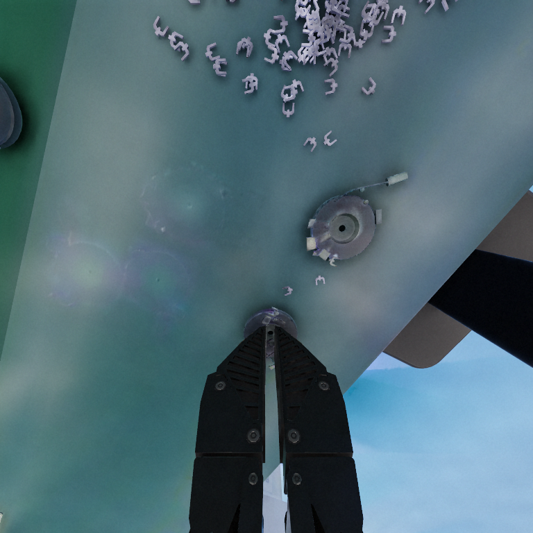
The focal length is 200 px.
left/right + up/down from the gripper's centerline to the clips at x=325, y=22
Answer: Move the gripper 1 in right and 7 in up.
